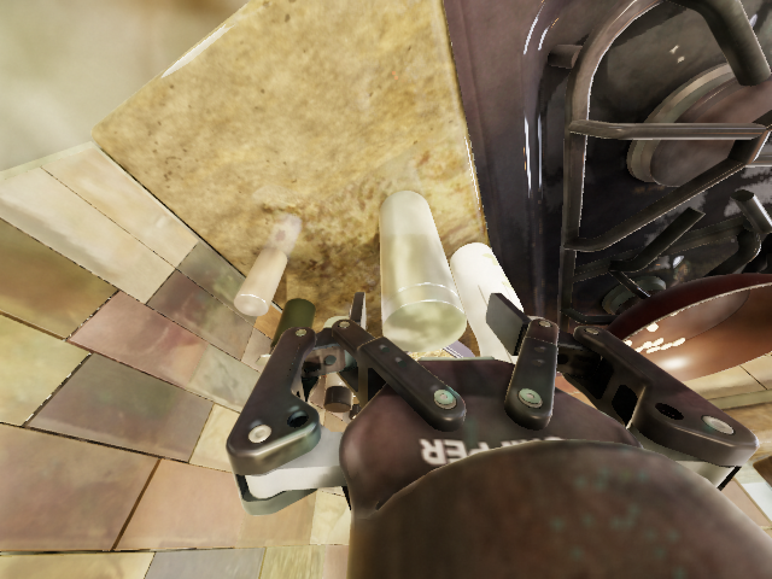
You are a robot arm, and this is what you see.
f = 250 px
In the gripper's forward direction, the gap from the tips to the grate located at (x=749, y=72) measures 0.030 meters.
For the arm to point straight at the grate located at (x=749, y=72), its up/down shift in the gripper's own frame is 0.133 meters up.
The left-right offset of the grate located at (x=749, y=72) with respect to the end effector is 0.193 meters to the right.
